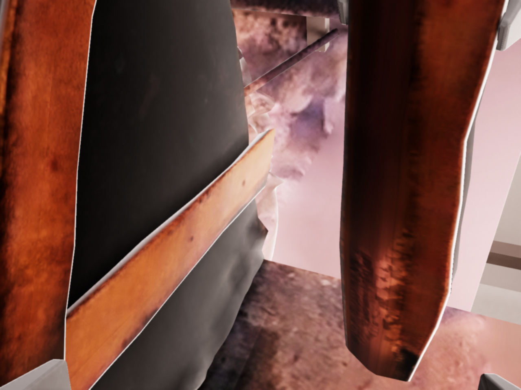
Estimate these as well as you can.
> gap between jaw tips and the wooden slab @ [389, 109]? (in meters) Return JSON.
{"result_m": 0.168}
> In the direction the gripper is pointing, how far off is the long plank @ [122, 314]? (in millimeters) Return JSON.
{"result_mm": 204}
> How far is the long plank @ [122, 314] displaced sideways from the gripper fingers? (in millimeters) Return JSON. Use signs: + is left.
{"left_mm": 107}
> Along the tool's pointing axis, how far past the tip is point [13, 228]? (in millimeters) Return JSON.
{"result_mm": 100}
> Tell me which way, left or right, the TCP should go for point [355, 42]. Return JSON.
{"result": "right"}
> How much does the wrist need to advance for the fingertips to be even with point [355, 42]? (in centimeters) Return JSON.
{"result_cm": 15.9}
